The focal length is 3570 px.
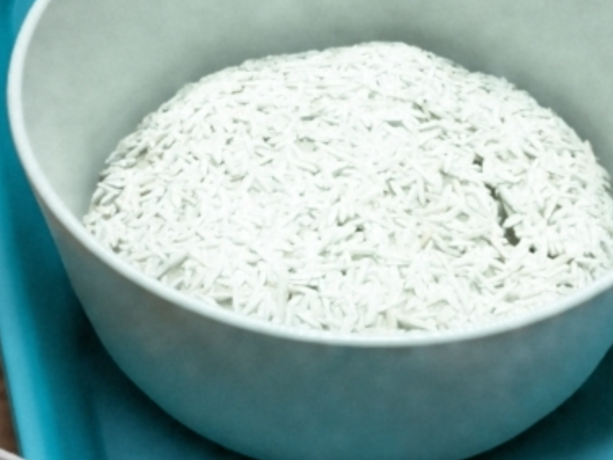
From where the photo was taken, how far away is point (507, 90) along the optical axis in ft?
2.09

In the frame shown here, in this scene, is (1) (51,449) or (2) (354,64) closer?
(1) (51,449)

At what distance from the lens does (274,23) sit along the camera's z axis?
647 mm

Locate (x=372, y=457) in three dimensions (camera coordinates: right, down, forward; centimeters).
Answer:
(1.1, 3.7, 58.6)

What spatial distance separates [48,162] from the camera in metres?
0.60

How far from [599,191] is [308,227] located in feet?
0.18

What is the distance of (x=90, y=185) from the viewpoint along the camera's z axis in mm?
625

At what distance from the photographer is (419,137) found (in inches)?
24.15

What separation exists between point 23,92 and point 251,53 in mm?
67

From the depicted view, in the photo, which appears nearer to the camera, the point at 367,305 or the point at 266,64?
the point at 367,305

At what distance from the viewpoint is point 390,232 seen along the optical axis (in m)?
0.60

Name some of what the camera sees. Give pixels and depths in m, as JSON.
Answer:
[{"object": "bowl", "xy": [589, 62], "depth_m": 0.631}, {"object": "rice", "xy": [343, 163], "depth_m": 0.607}]

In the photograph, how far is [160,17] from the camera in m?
0.63

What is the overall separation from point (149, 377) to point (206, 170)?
41mm

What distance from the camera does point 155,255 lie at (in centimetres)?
60.4

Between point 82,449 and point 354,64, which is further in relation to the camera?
point 354,64

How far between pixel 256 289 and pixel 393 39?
0.08m

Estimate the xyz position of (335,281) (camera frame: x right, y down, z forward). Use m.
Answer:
(0.005, 0.009, 0.592)
